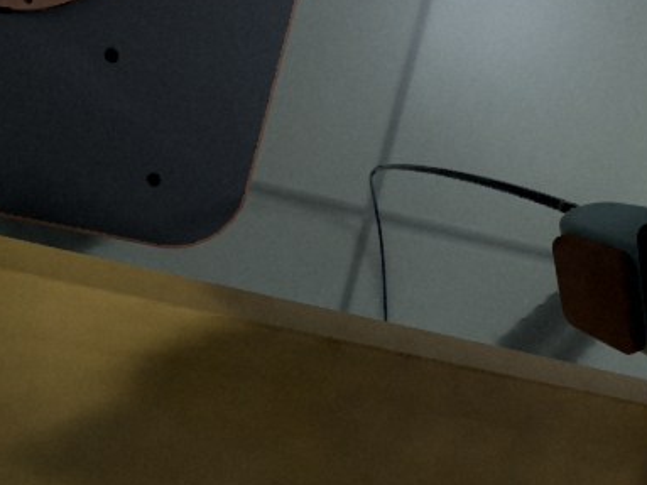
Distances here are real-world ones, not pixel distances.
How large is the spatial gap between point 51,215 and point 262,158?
35.8 centimetres

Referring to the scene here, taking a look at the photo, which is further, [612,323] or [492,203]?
[492,203]

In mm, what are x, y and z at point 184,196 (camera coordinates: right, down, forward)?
(-125, -41, 583)

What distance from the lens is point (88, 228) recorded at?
1.875 ft

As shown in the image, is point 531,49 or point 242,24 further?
point 531,49

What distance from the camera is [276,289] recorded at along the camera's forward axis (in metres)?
0.916

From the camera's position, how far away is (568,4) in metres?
0.920

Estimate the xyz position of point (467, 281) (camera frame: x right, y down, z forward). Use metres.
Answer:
(0.216, 0.059, 0.978)

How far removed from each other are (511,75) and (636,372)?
1.783ft

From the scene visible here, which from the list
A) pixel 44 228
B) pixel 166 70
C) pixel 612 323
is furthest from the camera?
pixel 44 228

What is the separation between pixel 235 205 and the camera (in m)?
0.595

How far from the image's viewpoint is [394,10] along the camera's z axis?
87.0 cm

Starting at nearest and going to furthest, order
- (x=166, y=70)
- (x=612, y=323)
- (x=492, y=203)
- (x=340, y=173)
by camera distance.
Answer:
(x=612, y=323) → (x=166, y=70) → (x=340, y=173) → (x=492, y=203)

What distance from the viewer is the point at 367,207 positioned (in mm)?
919

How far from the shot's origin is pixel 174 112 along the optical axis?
22.29 inches

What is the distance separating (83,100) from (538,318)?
0.754m

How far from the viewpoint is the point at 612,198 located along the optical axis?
39.44 inches

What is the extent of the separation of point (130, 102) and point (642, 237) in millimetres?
519

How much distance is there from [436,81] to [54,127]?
53.8cm

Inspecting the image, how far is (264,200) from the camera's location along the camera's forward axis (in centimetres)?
88.6

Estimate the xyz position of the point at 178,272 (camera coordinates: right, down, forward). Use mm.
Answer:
(-198, 41, 881)

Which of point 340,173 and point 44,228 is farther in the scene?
point 340,173

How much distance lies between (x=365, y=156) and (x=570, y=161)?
0.317 m
